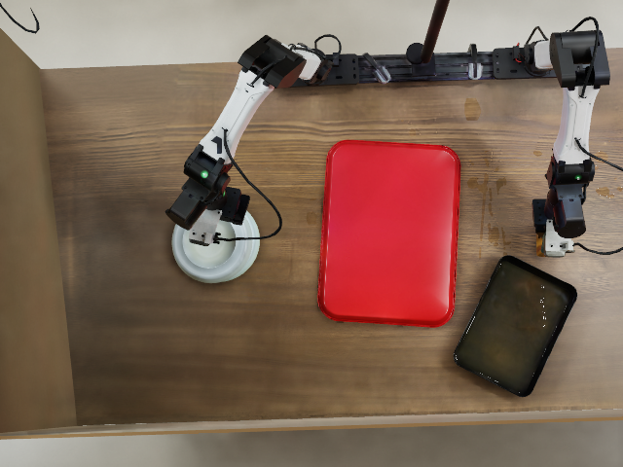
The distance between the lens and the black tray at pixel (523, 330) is 8.0 feet.
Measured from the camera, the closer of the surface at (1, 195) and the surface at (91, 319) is the surface at (1, 195).
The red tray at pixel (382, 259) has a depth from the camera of 8.0 feet.
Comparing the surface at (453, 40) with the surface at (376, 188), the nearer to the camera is the surface at (376, 188).
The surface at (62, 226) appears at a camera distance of 8.2 feet.
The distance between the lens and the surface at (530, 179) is 8.2 feet.
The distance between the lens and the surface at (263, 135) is 8.3 feet.
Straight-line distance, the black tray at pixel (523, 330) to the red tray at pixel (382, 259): 1.1 feet.
